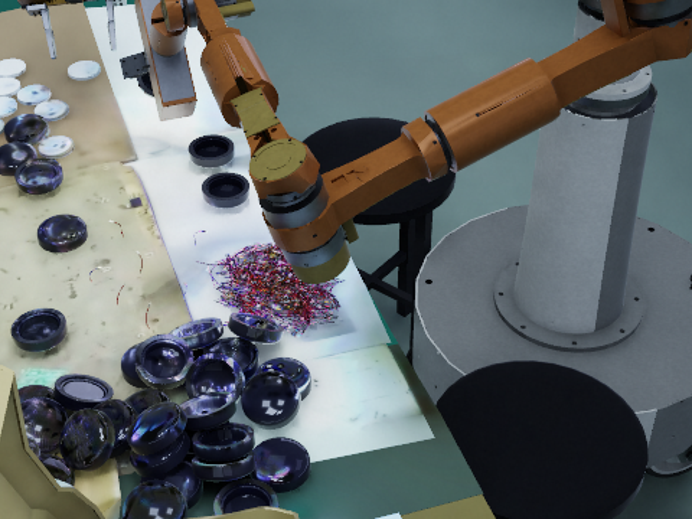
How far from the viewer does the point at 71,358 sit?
4.428 ft

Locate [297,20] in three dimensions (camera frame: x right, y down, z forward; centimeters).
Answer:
(-14.1, -69.6, 348.3)

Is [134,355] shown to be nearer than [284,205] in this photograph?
No

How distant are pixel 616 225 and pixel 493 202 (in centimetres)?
97.2

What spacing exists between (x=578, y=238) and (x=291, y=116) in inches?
54.42

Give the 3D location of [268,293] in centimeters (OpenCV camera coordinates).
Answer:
(-9.2, 4.1, 142.7)

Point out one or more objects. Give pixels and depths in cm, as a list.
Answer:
- white disc [56, 113]: 172.7 cm
- dark purple button [52, 240]: 148.5 cm
- round black disc [208, 154]: 164.9 cm

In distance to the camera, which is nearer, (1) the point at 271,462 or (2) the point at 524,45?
(1) the point at 271,462

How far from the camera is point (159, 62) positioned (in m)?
1.456

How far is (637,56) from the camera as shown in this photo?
1157 millimetres

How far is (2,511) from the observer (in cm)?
92.7

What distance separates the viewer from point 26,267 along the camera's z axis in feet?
4.827

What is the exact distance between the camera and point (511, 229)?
2197 millimetres

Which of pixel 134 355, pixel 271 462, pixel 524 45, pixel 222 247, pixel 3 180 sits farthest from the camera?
pixel 524 45

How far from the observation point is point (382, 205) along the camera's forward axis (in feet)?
6.742

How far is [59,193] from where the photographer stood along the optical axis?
158.7 cm

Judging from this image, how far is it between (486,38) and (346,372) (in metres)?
2.233

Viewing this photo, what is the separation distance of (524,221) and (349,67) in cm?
120.4
